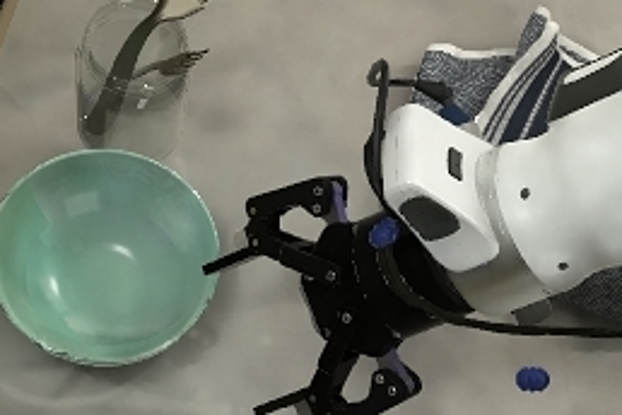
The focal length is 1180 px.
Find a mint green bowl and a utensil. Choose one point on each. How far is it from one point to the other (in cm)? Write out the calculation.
Mint green bowl: at (138, 244), depth ≈ 85.1 cm
Utensil: at (184, 6), depth ≈ 77.4 cm
Offset across the image ≈ 16.8 cm
Depth offset = 85.1 - 77.4 = 7.7 cm
Total distance = sqrt(offset across the image^2 + depth offset^2) = sqrt(16.8^2 + 7.7^2) = 18.5 cm
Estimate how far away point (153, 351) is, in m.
0.763
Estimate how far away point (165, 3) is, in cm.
77.0
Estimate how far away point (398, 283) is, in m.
0.613
